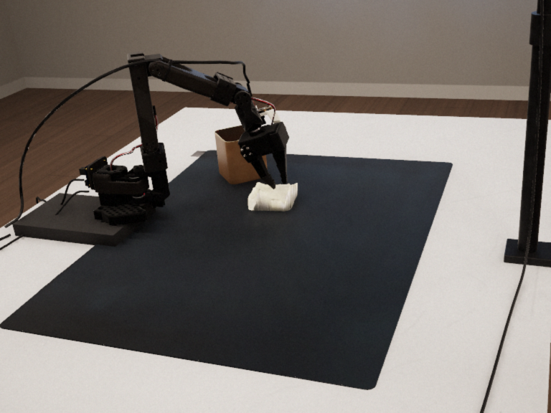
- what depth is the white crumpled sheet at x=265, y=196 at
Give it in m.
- The white crumpled sheet at x=265, y=196 sits about 1.125 metres away.
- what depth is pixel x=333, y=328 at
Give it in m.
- Pixel x=333, y=328 sits about 0.828 metres away.
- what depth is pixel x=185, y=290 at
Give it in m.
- Pixel x=185, y=290 sits about 0.934 metres away.
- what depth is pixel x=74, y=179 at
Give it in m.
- Pixel x=74, y=179 sits about 1.125 metres away.
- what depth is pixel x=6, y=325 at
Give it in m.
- Pixel x=6, y=325 sits about 0.892 metres away.
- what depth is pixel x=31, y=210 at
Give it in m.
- Pixel x=31, y=210 sits about 1.223 metres away.
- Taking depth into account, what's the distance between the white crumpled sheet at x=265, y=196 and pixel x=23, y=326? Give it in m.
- About 0.421 metres, straight-line.
